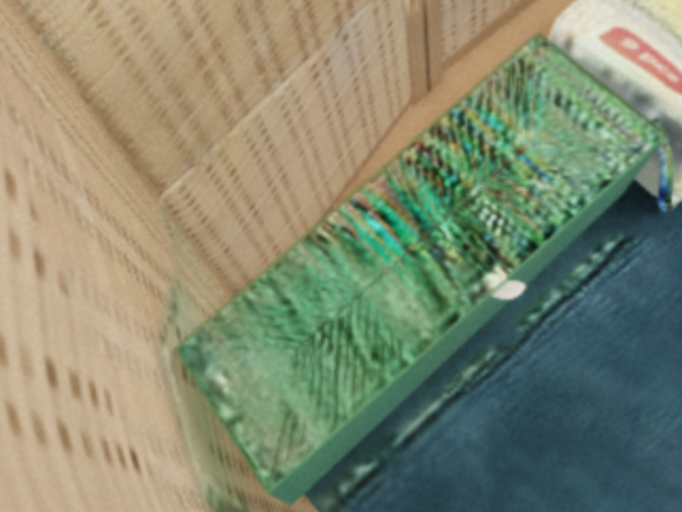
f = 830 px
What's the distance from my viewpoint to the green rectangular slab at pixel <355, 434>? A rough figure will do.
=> 0.41 m
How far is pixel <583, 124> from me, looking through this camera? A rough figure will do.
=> 0.41 m
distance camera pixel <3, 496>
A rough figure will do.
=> 0.20 m
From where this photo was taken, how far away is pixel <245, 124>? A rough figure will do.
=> 0.90 m
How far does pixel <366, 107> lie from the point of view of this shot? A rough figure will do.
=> 1.18 m
